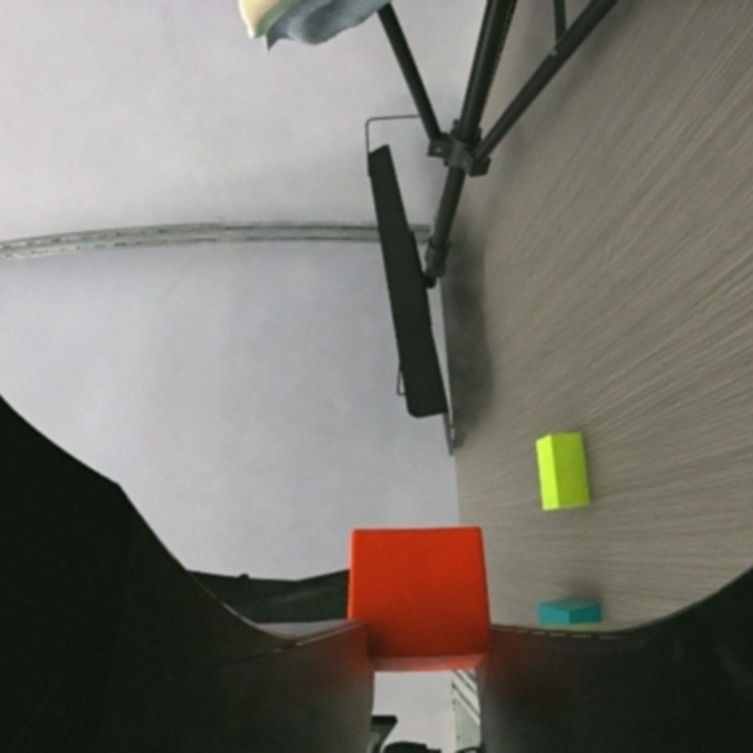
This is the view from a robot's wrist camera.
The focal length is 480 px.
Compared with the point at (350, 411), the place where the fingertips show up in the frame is lower.
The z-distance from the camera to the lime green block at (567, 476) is 0.31 m.
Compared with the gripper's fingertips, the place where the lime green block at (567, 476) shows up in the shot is higher.
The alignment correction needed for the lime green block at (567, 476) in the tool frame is 0.11 m right and 0.07 m down.
